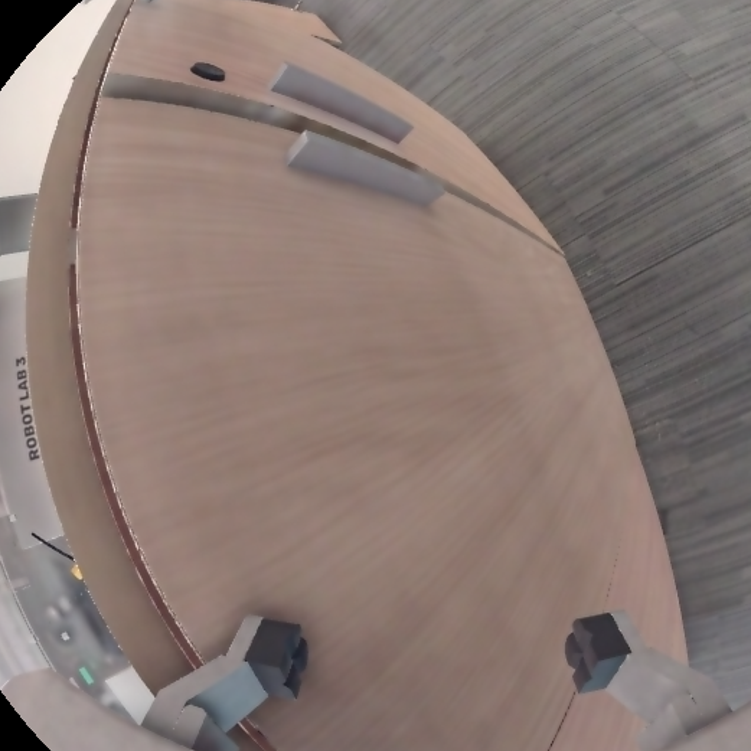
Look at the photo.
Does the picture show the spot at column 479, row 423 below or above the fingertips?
above

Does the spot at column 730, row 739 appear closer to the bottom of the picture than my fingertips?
yes

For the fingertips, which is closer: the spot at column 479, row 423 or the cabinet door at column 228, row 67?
spot at column 479, row 423

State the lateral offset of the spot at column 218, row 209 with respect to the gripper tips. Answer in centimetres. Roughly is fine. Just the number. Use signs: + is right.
-9

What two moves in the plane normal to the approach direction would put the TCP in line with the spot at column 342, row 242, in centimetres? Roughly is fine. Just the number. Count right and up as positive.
(-4, 12)

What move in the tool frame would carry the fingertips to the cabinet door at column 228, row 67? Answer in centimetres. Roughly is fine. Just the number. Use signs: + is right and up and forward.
(-12, 25, 11)

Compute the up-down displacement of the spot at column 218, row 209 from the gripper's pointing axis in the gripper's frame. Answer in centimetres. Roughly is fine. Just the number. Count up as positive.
13

